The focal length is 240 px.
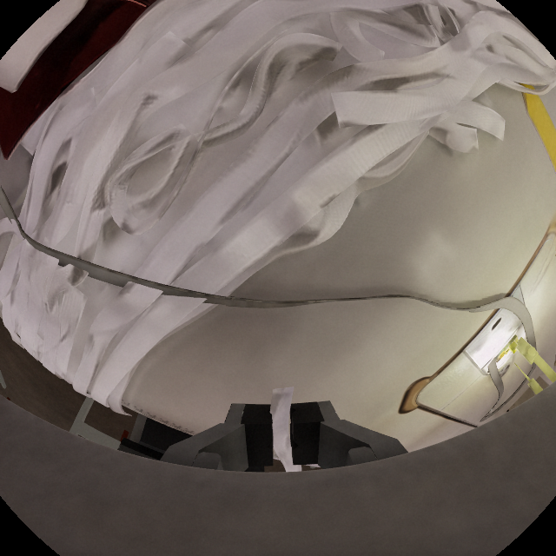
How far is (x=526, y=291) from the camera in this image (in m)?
0.117

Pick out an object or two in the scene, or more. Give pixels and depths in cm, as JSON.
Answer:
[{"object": "grey strip", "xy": [528, 328], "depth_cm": 13.6}]

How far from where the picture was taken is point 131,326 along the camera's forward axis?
0.309ft

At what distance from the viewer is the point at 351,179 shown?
0.232 feet

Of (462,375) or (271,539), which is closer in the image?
(271,539)

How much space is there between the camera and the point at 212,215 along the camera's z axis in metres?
0.069

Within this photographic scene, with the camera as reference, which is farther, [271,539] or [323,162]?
[323,162]

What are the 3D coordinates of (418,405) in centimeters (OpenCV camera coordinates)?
(11.5, 10.4, 15.7)

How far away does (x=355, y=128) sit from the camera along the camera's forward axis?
6.6 centimetres

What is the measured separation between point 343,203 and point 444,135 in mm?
55

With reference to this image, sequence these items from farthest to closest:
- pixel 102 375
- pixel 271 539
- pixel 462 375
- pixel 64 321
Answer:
pixel 462 375 → pixel 102 375 → pixel 64 321 → pixel 271 539

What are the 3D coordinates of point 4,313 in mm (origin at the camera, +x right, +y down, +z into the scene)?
(-170, 22, 80)

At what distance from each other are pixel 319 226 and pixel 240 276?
0.034 meters

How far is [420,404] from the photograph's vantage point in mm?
157

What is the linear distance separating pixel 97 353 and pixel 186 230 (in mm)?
80

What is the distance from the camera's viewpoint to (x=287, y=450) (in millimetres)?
86

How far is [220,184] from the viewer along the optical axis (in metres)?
0.064

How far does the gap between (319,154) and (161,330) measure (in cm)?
8.9
